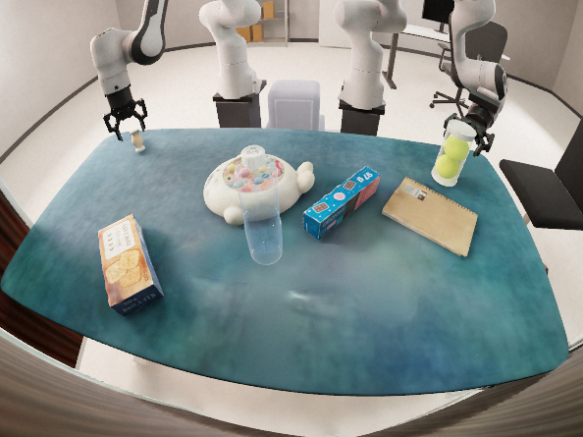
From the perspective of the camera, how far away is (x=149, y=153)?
0.787 meters

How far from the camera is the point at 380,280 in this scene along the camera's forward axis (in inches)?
19.28

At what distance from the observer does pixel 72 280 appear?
479 millimetres

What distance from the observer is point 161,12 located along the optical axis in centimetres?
52.2

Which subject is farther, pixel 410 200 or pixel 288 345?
pixel 410 200

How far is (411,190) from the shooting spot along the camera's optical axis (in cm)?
63.8

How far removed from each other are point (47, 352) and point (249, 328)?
2.745ft

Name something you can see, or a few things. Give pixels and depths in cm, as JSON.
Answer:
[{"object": "cookie box", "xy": [346, 197], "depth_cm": 55.7}, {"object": "clear water bottle", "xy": [257, 227], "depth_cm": 43.1}, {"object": "brown spiral notebook", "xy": [412, 203], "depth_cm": 60.8}]

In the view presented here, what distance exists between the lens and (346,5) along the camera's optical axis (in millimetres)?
666

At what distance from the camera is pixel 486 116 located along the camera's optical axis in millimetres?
598

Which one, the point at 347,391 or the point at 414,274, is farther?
the point at 414,274

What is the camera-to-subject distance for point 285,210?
60.7 cm

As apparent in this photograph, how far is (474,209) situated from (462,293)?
26.2cm

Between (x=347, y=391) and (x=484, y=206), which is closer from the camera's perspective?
(x=347, y=391)

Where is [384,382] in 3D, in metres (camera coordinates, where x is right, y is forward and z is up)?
(0.143, 0.364, -0.255)

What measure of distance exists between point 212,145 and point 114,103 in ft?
1.079

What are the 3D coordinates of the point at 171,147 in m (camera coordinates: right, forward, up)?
(-0.379, 0.802, 0.221)

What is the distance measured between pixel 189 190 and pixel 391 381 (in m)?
0.604
